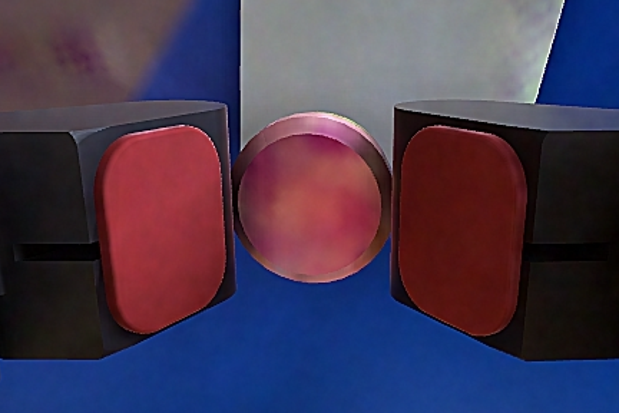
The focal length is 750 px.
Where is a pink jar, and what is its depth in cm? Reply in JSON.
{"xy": [341, 185], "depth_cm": 15.4}
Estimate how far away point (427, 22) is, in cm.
20.1
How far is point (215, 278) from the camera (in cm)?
14.6
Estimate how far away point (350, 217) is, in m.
0.16
